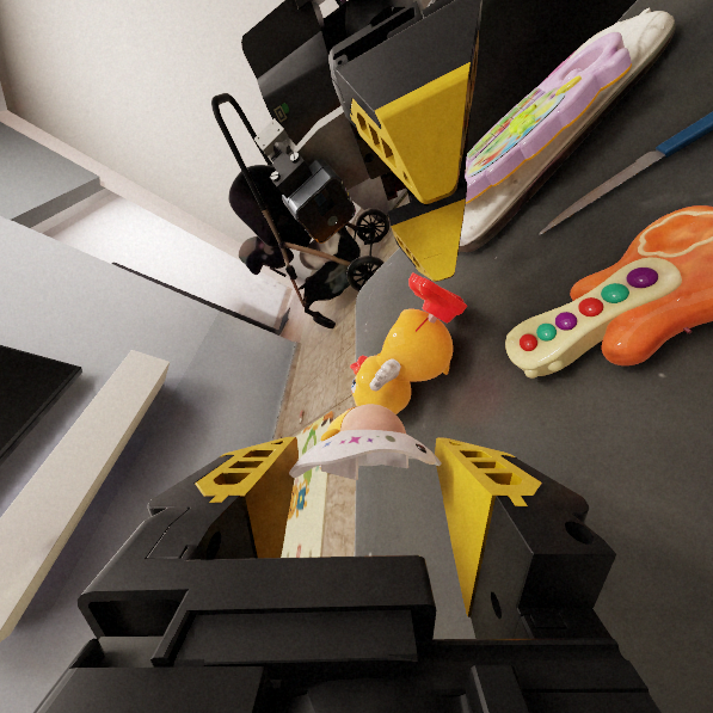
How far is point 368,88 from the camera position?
9.7cm

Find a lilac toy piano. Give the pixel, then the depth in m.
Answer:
(497,165), 0.270 m

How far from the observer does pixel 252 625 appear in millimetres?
47

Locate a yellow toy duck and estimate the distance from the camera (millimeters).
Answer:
(418, 350), 264 millimeters

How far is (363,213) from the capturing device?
5.706 ft

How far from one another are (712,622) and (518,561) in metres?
0.158

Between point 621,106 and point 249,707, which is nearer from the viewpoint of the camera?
point 249,707

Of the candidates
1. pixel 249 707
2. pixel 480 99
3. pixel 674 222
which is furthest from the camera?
pixel 480 99

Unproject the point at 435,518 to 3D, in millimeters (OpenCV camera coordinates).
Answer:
(79, 159, 251)

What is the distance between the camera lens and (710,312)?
0.139 metres

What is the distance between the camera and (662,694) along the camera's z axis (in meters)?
0.123

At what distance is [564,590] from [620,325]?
183mm

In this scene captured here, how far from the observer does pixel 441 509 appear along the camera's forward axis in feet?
0.819

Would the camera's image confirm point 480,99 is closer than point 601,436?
No

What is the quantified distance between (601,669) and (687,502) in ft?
0.557

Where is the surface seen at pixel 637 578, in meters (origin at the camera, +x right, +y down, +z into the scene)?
(0.159, 0.124, 0.140)

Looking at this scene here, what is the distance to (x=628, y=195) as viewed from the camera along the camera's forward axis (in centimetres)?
21.3

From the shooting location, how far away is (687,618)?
0.124 m

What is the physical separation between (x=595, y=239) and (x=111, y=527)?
206.2cm
